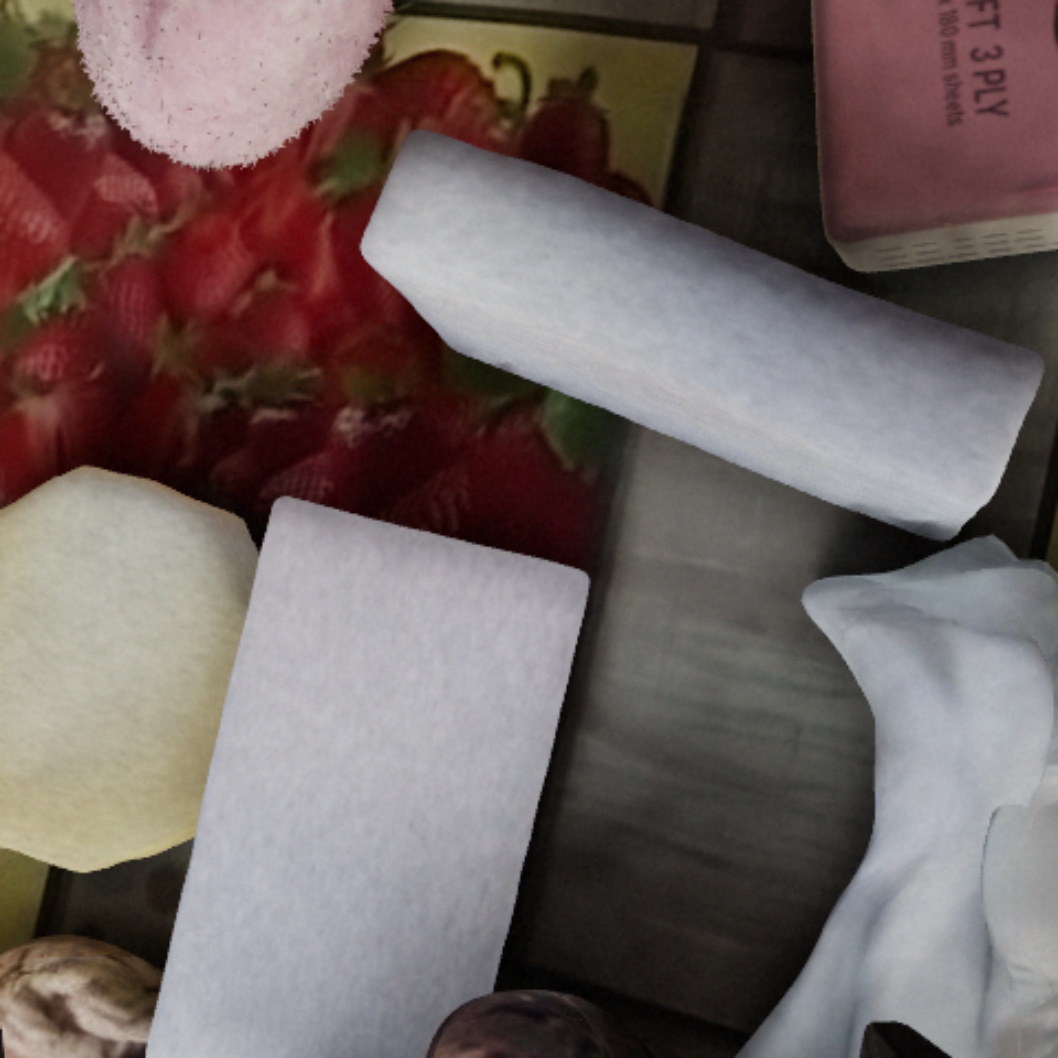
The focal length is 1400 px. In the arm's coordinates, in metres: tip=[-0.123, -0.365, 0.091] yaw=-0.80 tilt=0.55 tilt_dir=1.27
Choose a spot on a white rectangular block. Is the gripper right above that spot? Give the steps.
White rectangular block: at (360, 884)
Going straight down, the gripper lands at: (646, 869)
Error right in the picture ≈ -0.040 m
Error up in the picture ≈ -0.001 m
Picture right, in the arm's axes = (cos(yaw), sin(yaw)) = (cos(-0.80), sin(-0.80)) = (0.697, -0.717)
Picture up, in the arm's axes = (-sin(yaw), cos(yaw)) = (0.717, 0.697)
Move = error right · picture right + error up · picture up = -0.040 · (0.697, -0.717) + (-0.001) · (0.717, 0.697) = (-0.029, 0.028) m
New position = tip + move = (-0.123, -0.365) + (-0.029, 0.028) = (-0.152, -0.337) m
Length of the move = √((-0.029)² + 0.028²) = 0.040 m
Lined up (within 0.02 m)? 0.040 ≥ 0.02, so no
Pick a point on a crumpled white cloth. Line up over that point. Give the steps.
Crumpled white cloth: at (1023, 827)
Going straight down, the gripper lands at: (646, 869)
Error right in the picture ≈ 0.054 m
Error up in the picture ≈ 0.014 m
Picture right, in the arm's axes = (cos(yaw), sin(yaw)) = (cos(-0.80), sin(-0.80)) = (0.697, -0.717)
Picture up, in the arm's axes = (-sin(yaw), cos(yaw)) = (0.717, 0.697)
Move = error right · picture right + error up · picture up = 0.054 · (0.697, -0.717) + 0.014 · (0.717, 0.697) = (0.048, -0.029) m
New position = tip + move = (-0.123, -0.365) + (0.048, -0.029) = (-0.075, -0.394) m
Length of the move = √(0.048² + (-0.029)²) = 0.056 m
Lined up to begin with (within 0.02 m)? 0.056 ≥ 0.02, so no
